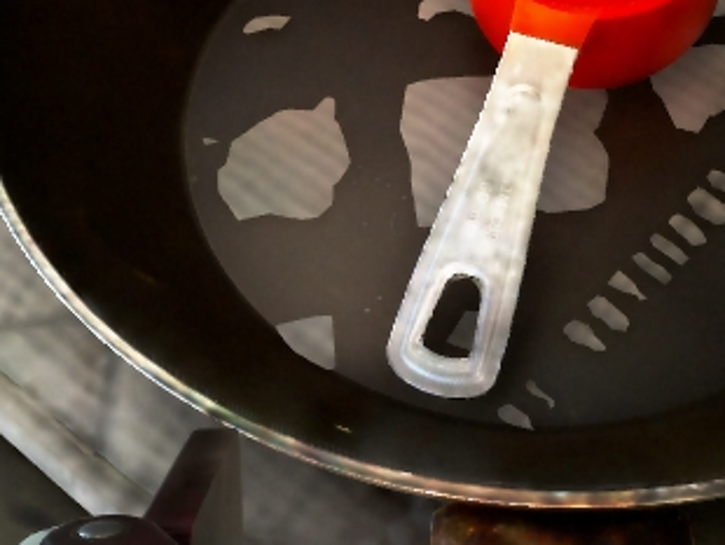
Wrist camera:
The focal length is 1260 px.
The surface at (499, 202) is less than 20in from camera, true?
yes
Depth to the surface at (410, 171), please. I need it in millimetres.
approx. 246mm
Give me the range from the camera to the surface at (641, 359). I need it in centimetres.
approx. 22.0cm
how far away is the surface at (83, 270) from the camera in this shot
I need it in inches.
approx. 8.1in
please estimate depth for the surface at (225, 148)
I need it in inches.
approx. 9.9in
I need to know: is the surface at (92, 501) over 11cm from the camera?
yes
